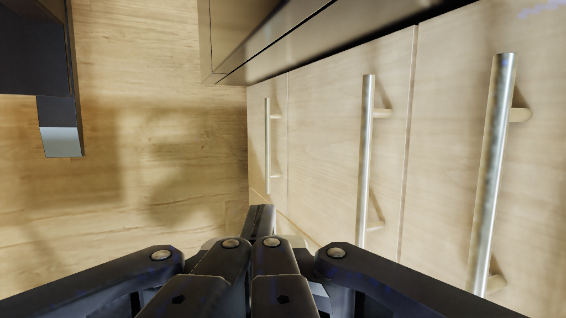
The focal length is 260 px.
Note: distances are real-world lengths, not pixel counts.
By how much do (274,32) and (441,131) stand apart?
0.21m

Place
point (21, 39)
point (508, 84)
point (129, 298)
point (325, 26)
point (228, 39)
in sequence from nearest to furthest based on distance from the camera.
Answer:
point (129, 298)
point (508, 84)
point (325, 26)
point (228, 39)
point (21, 39)

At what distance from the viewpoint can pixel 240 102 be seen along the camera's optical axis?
34.42 inches

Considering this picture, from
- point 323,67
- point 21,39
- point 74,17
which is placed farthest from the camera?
point 74,17

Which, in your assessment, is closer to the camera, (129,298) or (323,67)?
(129,298)

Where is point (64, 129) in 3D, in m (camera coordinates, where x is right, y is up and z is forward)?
(-0.514, 0.070, 0.615)

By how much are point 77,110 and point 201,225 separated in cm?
47.8

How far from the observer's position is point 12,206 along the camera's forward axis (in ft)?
2.22

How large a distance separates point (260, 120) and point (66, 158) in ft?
1.76

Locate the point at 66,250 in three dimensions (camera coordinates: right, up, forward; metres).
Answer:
(-0.612, -0.258, 0.738)

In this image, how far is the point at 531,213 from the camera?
0.18 meters

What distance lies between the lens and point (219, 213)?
90.1cm

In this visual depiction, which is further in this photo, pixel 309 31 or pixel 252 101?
pixel 252 101

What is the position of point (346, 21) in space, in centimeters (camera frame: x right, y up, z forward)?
(6.7, 14.3, 27.3)

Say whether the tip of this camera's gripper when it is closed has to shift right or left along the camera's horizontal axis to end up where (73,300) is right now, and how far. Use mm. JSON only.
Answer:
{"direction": "left", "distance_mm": 35}

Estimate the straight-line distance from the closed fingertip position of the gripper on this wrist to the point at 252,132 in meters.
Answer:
0.65

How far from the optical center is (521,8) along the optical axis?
176 mm

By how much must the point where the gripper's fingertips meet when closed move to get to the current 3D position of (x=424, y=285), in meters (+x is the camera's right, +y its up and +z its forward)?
(0.041, 0.004, -0.066)

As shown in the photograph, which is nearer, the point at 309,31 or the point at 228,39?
the point at 309,31

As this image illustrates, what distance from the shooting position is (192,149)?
0.83 metres

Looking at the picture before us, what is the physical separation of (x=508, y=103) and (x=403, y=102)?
0.11 metres

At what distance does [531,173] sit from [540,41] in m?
0.09

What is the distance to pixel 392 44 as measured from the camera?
277 millimetres

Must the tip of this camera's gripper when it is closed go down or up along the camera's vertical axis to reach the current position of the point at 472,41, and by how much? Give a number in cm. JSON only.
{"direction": "up", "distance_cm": 12.4}

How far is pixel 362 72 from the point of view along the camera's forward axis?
322 millimetres

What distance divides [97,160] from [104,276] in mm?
828

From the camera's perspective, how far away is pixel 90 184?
738mm
